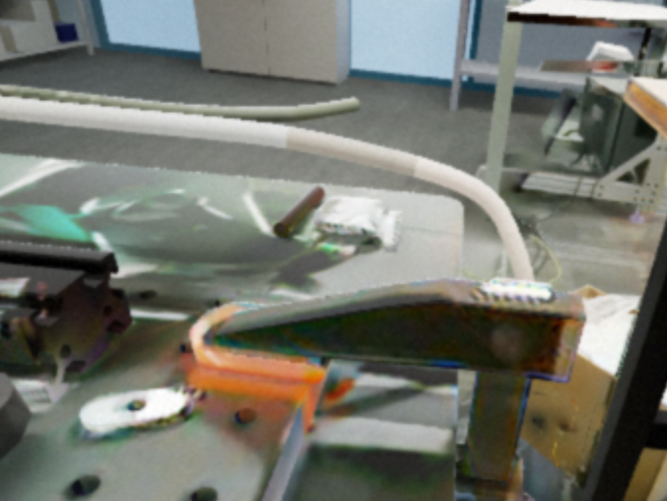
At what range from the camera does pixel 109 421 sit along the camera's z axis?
5.34 inches

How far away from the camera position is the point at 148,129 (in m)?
0.155

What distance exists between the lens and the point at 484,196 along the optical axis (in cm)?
14.9

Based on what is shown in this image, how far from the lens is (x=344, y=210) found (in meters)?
0.269

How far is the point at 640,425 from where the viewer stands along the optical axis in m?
0.508

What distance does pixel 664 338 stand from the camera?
1.520ft

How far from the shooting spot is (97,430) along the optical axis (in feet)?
0.447

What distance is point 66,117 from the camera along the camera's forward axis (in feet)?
0.519
